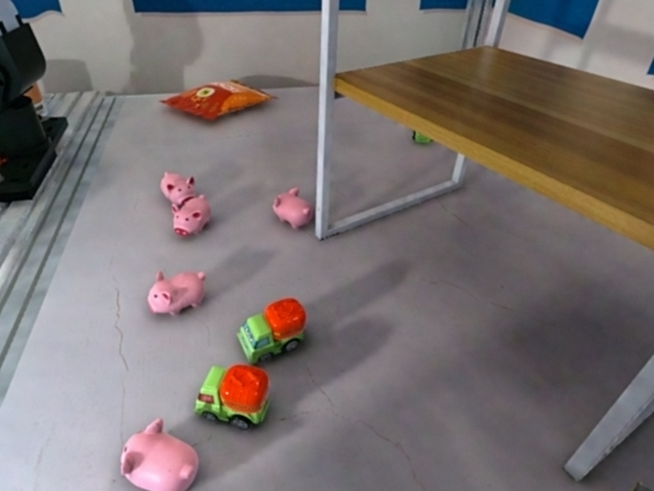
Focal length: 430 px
Estimate the real-world distance between the toy car @ (269,335) and the pink plastic toy @ (293,208). approx. 17.3 cm
Estimate how far from the lens the toy car @ (269,335) is. approx. 31.8 cm
depth of the packet @ (214,101) approx. 69.6 cm
How much further away from here is the pink plastic toy @ (293,208) than the spot at pixel (122,441)? approx. 17.9 cm
What's the distance to the spot at pixel (91,257) from the camera position? approx. 41.8 cm
Which is farther from the spot the photo was taken from, the spot at pixel (336,385) or the spot at pixel (517,309)? the spot at pixel (517,309)
How far is the spot at pixel (445,228) away from the packet @ (214,101)? approx. 43.6 cm
